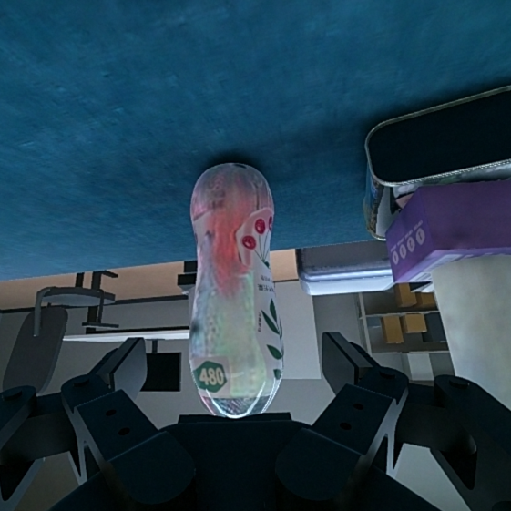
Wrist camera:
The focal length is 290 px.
<question>how much further forward from the jaw tips to the spot at 332,206</question>
<answer>About 0.175 m.</answer>
<question>Tell me how far the end effector's fingertips are from the drink bottle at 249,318.</question>
<answer>It's 0.042 m.</answer>
<question>What is the distance between the camera and the black luncheon meat can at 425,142?</question>
<answer>About 0.182 m.</answer>
<question>For the purple box at 431,218, what's the left/right correction for the gripper?</question>
<answer>Maybe 0.118 m right.</answer>
